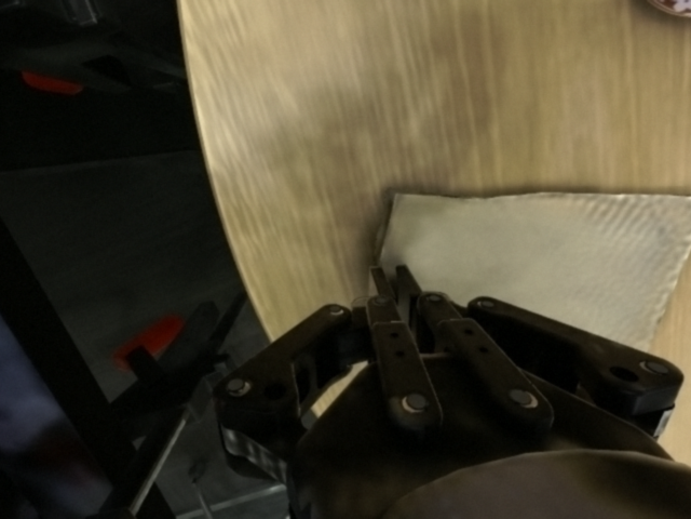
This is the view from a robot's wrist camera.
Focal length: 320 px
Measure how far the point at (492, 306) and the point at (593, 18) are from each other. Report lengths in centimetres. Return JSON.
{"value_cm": 13.3}
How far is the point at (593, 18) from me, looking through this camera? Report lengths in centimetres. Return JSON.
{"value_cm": 14.2}
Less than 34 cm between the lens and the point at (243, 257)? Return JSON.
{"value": true}
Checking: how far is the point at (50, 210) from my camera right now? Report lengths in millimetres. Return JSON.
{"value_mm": 869}
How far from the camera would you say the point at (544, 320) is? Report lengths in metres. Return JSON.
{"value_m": 0.113}
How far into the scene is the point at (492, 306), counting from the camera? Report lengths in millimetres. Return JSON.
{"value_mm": 122}
